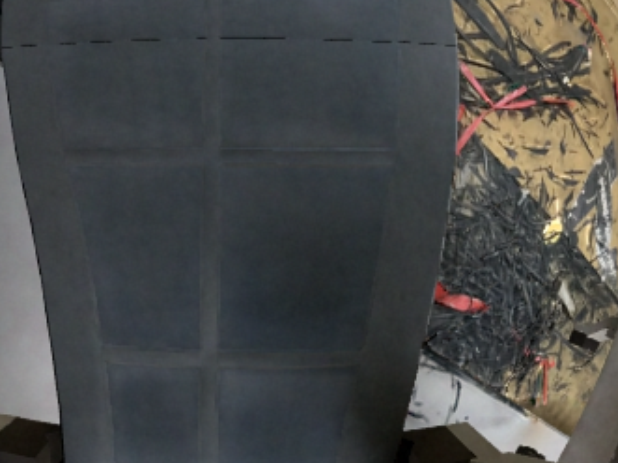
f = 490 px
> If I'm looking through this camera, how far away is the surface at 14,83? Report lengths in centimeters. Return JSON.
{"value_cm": 7.3}
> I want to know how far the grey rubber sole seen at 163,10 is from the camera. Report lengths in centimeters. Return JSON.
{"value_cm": 7.8}
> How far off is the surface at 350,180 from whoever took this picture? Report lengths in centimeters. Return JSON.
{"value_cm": 8.2}
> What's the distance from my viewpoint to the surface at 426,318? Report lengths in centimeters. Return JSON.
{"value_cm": 8.3}
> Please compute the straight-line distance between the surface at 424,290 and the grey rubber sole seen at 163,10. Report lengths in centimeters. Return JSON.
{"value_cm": 6.8}
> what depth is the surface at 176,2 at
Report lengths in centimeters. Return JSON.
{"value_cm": 7.9}
